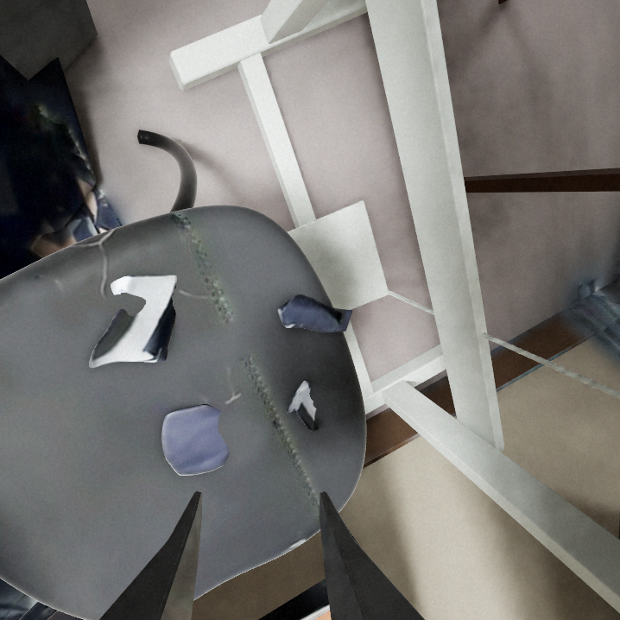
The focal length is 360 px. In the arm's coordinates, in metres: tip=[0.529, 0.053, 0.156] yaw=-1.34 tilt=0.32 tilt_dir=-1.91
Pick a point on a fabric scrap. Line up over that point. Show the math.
Fabric scrap: at (155, 321)
Going straight down, the gripper lands at: (205, 343)
Error right in the image: about -0.042 m
Error up in the image: about 0.028 m
Image right, in the arm's axes = (cos(yaw), sin(yaw)) = (cos(-1.34), sin(-1.34)) = (0.229, -0.973)
Image up, in the arm's axes = (-sin(yaw), cos(yaw)) = (0.973, 0.229)
Move = error right * image right + error up * image up = -0.042 * (0.229, -0.973) + 0.028 * (0.973, 0.229) = (0.018, 0.047) m
New position = tip + move = (0.529, 0.053) + (0.018, 0.047) = (0.547, 0.100) m
Length of the move = sqrt(0.018^2 + 0.047^2) = 0.050 m
Lined up before moving (within 0.02 m)? 0.050 >= 0.02, so no
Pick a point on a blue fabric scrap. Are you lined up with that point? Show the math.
Blue fabric scrap: at (301, 313)
Going straight down, the gripper lands at: (205, 343)
Error right in the image: about 0.089 m
Error up in the image: about 0.024 m
Image right, in the arm's axes = (cos(yaw), sin(yaw)) = (cos(-1.34), sin(-1.34)) = (0.229, -0.973)
Image up, in the arm's axes = (-sin(yaw), cos(yaw)) = (0.973, 0.229)
Move = error right * image right + error up * image up = 0.089 * (0.229, -0.973) + 0.024 * (0.973, 0.229) = (0.044, -0.081) m
New position = tip + move = (0.529, 0.053) + (0.044, -0.081) = (0.573, -0.028) m
Length of the move = sqrt(0.044^2 + (-0.081)^2) = 0.092 m
Lined up (within 0.02 m)? 0.092 >= 0.02, so no
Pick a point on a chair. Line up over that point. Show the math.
Chair: at (31, 481)
Going straight down, the gripper lands at: (205, 343)
Error right in the image: about -0.164 m
Error up in the image: about -0.120 m
Image right, in the arm's axes = (cos(yaw), sin(yaw)) = (cos(-1.34), sin(-1.34)) = (0.229, -0.973)
Image up, in the arm's axes = (-sin(yaw), cos(yaw)) = (0.973, 0.229)
Move = error right * image right + error up * image up = -0.164 * (0.229, -0.973) + (-0.120) * (0.973, 0.229) = (-0.154, 0.132) m
New position = tip + move = (0.529, 0.053) + (-0.154, 0.132) = (0.375, 0.185) m
Length of the move = sqrt((-0.154)^2 + 0.132^2) = 0.203 m
Lined up before moving (within 0.02 m)? 0.203 >= 0.02, so no
